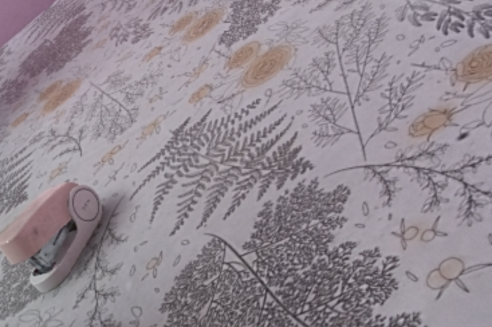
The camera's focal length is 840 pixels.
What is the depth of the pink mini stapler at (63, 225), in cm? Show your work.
Real size ≈ 5.8 cm
Edges: (28, 261), (96, 193)
Size in the image = √((96 − 28)² + (261 − 193)²) = 96 px
Depth = focal length × real size ÷ size in the image = 840 × 5.8 ÷ 96 = 50.8 cm
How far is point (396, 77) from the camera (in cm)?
43.0
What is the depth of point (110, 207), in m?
0.524
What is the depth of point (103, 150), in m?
0.602
